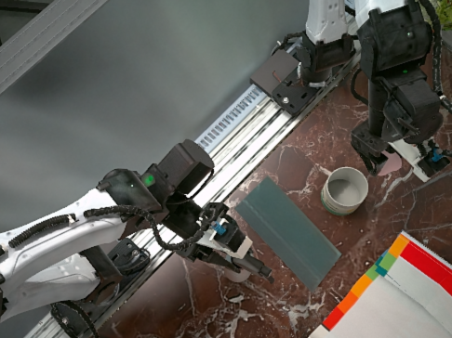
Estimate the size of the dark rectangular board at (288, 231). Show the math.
True size ≈ 21.8 cm
Endpoints: (251, 192), (327, 273)
Size in the image = √((327 - 251)² + (273 - 192)²) = 111 px
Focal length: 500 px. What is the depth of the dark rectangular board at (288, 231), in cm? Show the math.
Distance from the camera = focal length · true size / size in the image = 500 · 21.8 / 111 = 98.2 cm
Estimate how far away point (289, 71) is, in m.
1.048
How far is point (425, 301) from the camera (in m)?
0.920
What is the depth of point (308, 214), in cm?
98.5
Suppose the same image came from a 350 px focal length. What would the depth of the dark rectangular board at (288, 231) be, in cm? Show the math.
Distance from the camera = focal length · true size / size in the image = 350 · 21.8 / 111 = 68.7 cm
